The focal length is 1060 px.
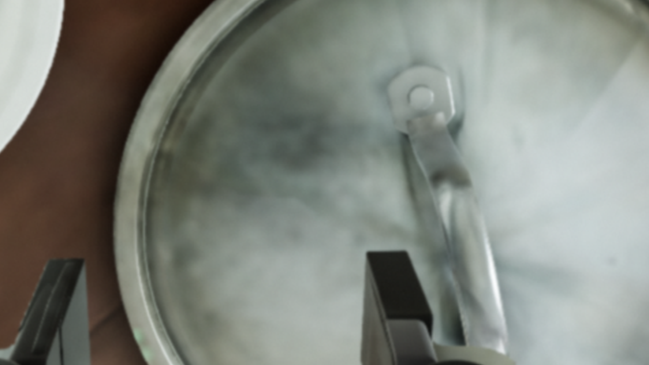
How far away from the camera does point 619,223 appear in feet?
1.025

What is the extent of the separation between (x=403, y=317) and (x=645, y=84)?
0.163 m

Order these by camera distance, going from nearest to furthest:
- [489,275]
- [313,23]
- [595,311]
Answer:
1. [489,275]
2. [313,23]
3. [595,311]

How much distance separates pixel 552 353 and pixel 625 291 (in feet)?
0.092

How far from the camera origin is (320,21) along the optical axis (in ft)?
0.945

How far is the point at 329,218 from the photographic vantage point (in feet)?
0.990

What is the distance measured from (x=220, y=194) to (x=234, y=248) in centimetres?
1.7

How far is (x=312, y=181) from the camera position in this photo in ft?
0.979

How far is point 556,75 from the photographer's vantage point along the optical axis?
0.297 metres

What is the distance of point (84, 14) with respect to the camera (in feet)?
0.944

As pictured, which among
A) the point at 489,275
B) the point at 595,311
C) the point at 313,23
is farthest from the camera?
the point at 595,311

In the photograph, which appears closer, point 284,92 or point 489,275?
point 489,275

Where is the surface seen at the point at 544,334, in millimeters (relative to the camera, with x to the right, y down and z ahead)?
(65, 45, 321)

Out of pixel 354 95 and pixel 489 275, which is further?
pixel 354 95

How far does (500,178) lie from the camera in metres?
0.302

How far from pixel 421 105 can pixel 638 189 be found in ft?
0.230

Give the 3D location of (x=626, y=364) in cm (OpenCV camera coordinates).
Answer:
(9.2, 5.5, 33.3)

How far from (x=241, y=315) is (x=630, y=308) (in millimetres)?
116

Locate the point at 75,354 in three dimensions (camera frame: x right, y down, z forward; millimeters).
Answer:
(-42, 29, 176)

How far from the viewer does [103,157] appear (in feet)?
0.991

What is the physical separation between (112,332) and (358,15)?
122 mm

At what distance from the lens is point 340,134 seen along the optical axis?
295 millimetres
